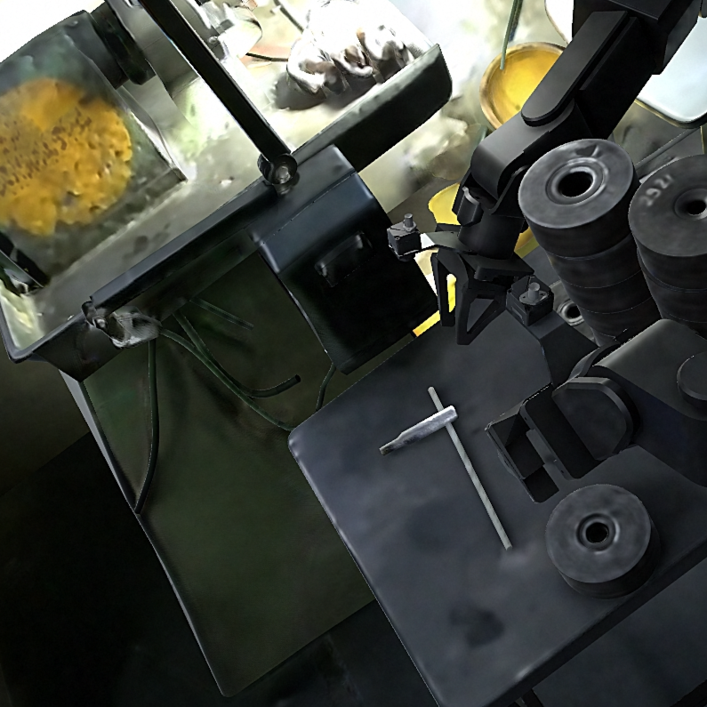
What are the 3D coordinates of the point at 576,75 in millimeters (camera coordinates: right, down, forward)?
(208, -259, 963)

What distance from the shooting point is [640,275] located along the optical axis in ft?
2.889

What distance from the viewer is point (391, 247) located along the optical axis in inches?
39.33

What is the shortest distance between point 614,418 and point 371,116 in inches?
21.99

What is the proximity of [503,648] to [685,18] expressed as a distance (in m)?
0.630

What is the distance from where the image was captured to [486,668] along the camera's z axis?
3.141 feet

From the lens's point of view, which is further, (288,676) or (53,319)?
(288,676)

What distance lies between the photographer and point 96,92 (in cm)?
115.7

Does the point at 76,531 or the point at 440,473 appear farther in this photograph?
the point at 76,531

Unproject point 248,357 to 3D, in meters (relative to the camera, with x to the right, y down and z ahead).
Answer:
(-0.132, 0.004, 1.320)

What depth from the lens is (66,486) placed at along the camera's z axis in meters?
2.190

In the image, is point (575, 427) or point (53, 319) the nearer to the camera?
point (575, 427)

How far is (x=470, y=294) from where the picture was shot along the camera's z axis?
1.003 metres

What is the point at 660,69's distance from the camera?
3.389 feet

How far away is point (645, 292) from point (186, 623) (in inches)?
47.99

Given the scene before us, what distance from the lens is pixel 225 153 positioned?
124.5 cm

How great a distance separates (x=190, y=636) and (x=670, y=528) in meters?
1.099

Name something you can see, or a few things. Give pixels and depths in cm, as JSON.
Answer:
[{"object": "dark grey wheel", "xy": [581, 205], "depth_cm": 83.5}]
